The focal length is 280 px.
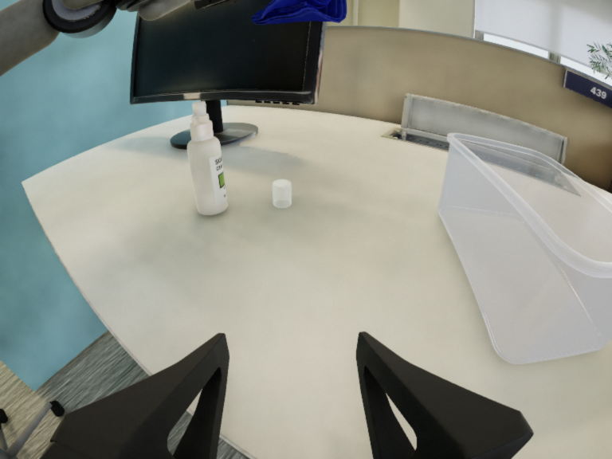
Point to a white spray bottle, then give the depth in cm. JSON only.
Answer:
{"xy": [208, 151], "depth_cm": 26.3}

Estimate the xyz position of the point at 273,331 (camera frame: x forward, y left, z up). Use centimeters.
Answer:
(17.8, 2.1, -6.8)

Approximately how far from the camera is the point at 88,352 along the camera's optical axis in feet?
2.751

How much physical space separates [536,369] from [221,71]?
2.002 feet

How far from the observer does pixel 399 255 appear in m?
0.247

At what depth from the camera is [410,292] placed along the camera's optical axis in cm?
20.8

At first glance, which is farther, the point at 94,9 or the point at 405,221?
the point at 405,221

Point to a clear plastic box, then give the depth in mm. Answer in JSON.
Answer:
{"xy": [555, 296], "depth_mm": 105}

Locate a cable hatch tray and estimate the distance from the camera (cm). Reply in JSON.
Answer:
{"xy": [396, 131], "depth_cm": 66.2}

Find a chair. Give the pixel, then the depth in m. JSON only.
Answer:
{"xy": [57, 409], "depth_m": 0.570}

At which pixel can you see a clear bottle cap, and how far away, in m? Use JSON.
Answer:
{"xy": [280, 201], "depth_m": 0.311}

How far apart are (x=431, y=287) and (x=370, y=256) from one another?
0.200 ft

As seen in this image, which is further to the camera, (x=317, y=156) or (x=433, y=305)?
(x=317, y=156)

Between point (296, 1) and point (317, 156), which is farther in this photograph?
point (317, 156)

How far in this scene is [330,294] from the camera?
208 millimetres

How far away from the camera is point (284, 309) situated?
0.195 metres

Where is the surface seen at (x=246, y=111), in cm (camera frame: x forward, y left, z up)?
(89.0, 20.3, 40.4)

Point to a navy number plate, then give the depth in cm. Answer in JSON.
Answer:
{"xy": [578, 87], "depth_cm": 41.4}

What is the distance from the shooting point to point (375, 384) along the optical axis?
0.308 ft

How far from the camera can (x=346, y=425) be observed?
0.124 meters

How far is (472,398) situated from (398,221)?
259 millimetres

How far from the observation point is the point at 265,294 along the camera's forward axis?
20.7 centimetres

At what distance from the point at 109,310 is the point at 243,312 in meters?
0.113
